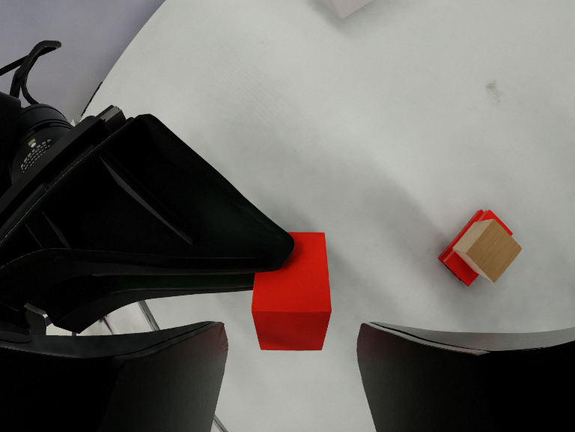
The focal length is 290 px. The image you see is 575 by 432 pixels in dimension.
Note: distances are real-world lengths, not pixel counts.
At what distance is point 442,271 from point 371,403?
0.168 metres

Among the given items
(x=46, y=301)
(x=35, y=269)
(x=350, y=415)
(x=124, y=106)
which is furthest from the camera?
(x=124, y=106)

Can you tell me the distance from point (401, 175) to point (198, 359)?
0.209m

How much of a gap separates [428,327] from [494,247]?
0.108 metres

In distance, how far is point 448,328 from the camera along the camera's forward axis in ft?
0.648

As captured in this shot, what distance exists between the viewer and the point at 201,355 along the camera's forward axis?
0.063 metres

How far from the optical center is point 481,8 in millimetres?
189

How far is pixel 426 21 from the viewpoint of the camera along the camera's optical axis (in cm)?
21.3

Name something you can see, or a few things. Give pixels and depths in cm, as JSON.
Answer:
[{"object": "tan wood block", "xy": [491, 244], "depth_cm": 12.7}]

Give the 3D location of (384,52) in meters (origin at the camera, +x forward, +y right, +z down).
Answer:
(0.230, 0.091, -0.152)

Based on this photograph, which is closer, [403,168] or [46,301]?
[46,301]

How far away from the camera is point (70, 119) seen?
1.609 ft

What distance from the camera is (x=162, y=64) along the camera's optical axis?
354 millimetres

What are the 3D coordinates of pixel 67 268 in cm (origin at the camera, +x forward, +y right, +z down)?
(8.5, -8.2, 2.0)

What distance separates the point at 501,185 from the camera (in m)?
0.187

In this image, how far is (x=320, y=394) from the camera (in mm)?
237

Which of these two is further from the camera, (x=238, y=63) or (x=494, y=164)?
(x=238, y=63)

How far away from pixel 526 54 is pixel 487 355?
0.295 meters
